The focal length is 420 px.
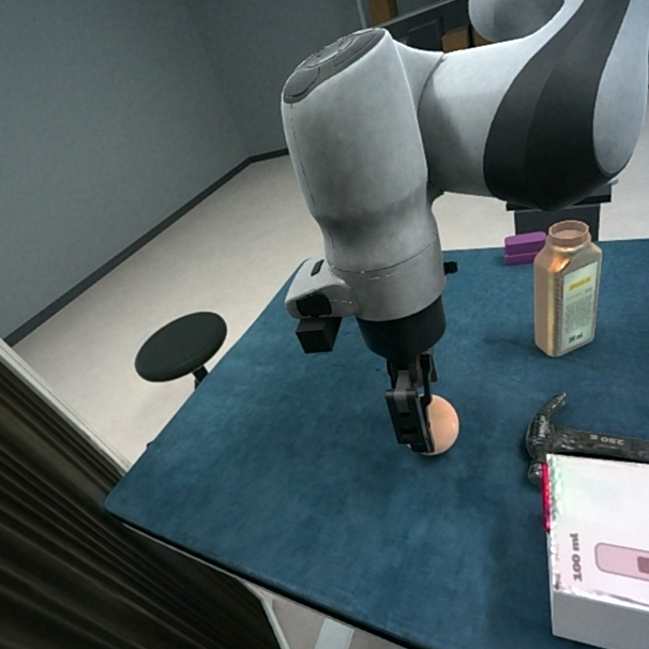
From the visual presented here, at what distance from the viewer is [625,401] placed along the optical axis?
1.439 feet

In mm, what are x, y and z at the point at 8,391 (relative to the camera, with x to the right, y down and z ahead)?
(-396, 84, 527)

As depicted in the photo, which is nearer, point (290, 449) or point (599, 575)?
point (599, 575)

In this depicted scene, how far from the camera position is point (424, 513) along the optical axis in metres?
0.41

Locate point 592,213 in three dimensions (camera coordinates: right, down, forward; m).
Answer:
(0.478, -0.197, 0.753)

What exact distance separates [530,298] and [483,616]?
418mm

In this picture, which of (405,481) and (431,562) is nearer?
(431,562)

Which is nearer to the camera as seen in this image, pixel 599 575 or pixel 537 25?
pixel 599 575

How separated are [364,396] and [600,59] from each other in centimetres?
42.3

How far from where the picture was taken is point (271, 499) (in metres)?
0.48

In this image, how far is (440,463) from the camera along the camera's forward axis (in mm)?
449

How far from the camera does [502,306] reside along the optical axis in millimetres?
611

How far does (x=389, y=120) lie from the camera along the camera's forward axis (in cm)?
24.4

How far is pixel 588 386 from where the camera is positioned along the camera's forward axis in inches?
18.35

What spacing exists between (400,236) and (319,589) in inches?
12.70

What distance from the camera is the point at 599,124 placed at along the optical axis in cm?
21.9

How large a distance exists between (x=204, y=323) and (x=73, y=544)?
1.03 meters
